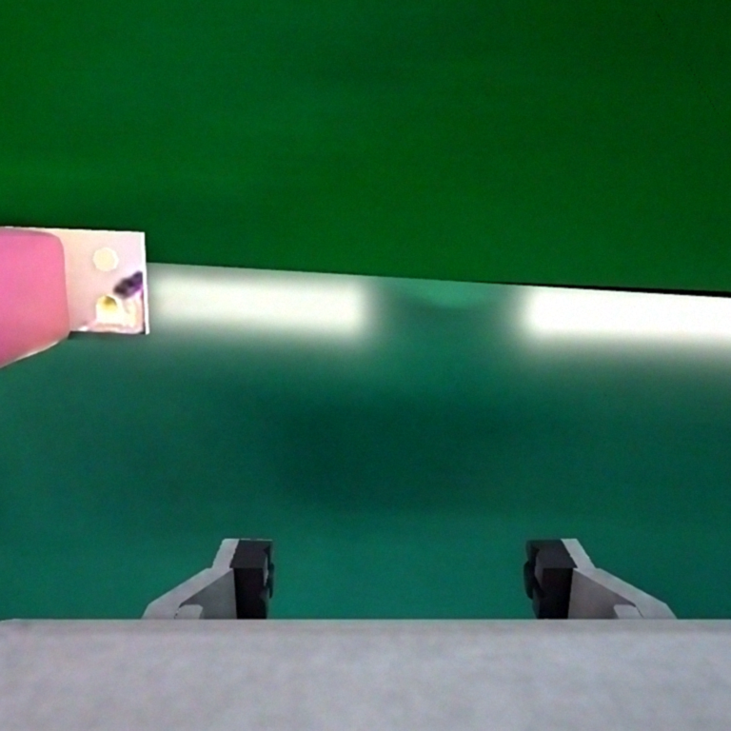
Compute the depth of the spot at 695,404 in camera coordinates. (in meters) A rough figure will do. Close to 0.23 meters.
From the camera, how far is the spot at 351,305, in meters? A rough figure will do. The depth is 0.23 meters.
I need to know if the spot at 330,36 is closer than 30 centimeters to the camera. Yep.
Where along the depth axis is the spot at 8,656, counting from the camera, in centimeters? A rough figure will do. About 12 centimeters from the camera.
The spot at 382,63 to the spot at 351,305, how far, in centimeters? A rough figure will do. ~9 centimeters
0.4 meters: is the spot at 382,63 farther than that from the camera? Nope.
